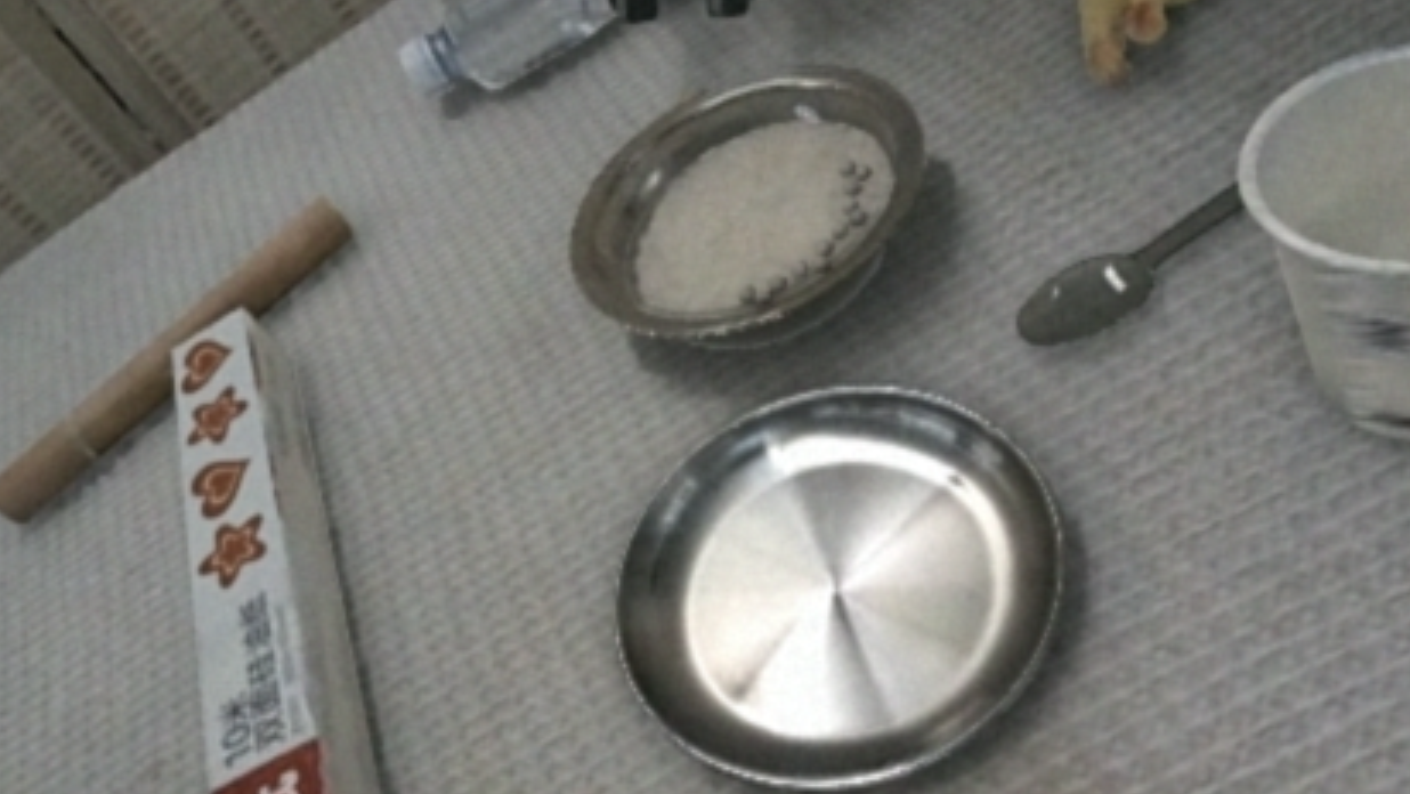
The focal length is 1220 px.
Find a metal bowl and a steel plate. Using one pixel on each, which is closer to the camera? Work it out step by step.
Metal bowl: at (850, 94), depth ≈ 46.4 cm
Steel plate: at (912, 556), depth ≈ 38.0 cm
Comparison: 38.0 < 46.4
Answer: steel plate
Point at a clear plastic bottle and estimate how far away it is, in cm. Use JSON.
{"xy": [494, 53], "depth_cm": 61.9}
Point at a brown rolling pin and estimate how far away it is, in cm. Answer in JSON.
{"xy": [25, 494], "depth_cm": 60.4}
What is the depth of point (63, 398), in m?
0.677
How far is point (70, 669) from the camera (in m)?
0.539
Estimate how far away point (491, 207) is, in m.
0.594
